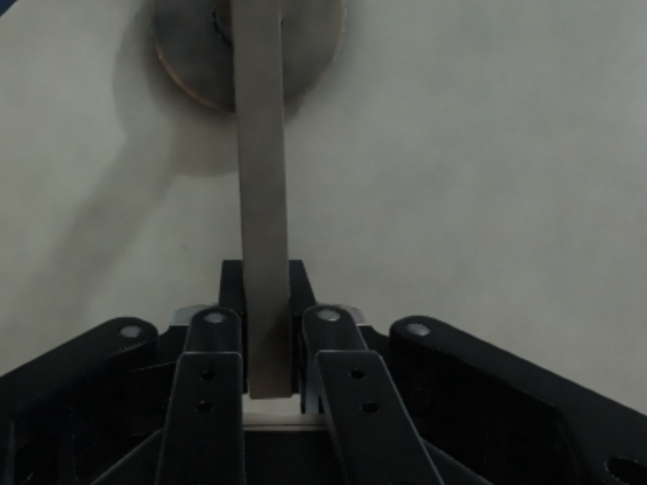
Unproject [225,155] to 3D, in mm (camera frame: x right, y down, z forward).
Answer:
(-37, -32, 195)

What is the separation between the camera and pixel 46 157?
0.601 ft

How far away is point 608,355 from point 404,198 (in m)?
0.104

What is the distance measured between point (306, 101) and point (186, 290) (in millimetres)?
84

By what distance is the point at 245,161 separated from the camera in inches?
5.20

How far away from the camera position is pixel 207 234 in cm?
20.2

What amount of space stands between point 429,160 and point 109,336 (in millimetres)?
136

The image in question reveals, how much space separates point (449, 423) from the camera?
5.28 inches

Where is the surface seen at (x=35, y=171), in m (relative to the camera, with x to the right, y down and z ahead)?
(-0.106, -0.025, 0.184)

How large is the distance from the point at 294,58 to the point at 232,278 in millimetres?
78

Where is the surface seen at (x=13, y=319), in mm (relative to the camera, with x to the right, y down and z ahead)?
(-118, 29, 198)

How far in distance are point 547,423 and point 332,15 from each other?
0.433 ft

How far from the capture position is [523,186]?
0.717 feet

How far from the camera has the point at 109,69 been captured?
17.9 cm

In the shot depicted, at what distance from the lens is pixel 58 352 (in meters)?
0.107

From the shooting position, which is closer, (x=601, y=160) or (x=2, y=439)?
(x=2, y=439)

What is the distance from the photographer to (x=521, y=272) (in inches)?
8.98

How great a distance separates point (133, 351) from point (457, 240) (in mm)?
141

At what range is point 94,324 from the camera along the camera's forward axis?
0.669ft
